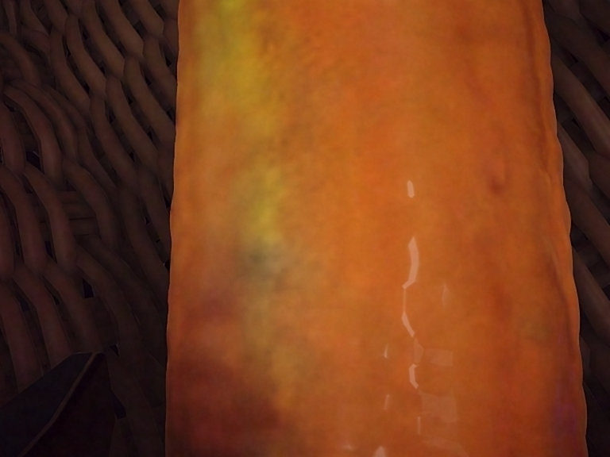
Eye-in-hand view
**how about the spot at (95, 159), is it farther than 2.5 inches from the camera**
Yep

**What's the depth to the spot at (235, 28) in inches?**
2.8 inches

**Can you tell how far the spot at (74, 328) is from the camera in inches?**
4.3 inches

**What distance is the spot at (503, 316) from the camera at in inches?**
2.4 inches

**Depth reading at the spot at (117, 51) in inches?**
5.5 inches

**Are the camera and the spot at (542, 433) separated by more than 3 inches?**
Nope

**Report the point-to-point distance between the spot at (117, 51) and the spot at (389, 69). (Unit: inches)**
3.4 inches

